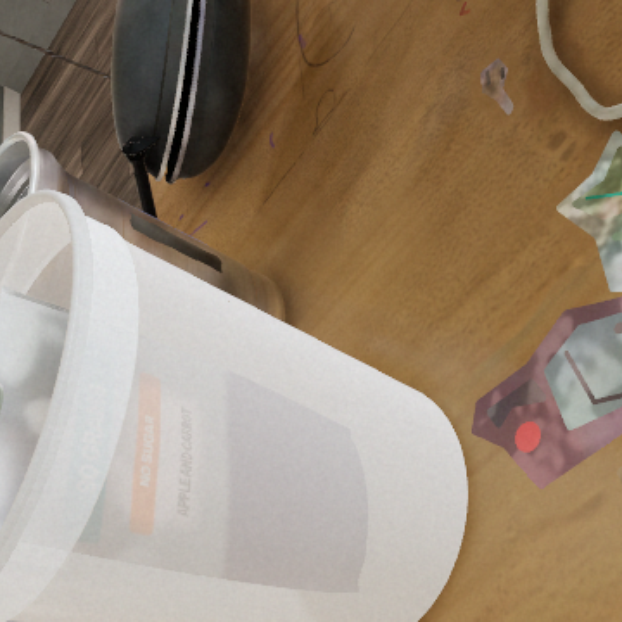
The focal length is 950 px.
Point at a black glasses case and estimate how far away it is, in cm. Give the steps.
Location: (201, 75)
Edges: (112, 108), (241, 108)
Size in the image = 241 - 112 = 129 px
True size ~ 6.3 cm
Distance = focal length * true size / size in the image = 950 * 6.3 / 129 = 46.4 cm
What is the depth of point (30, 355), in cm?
26.9
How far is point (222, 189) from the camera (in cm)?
47.8
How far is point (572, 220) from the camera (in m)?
0.282
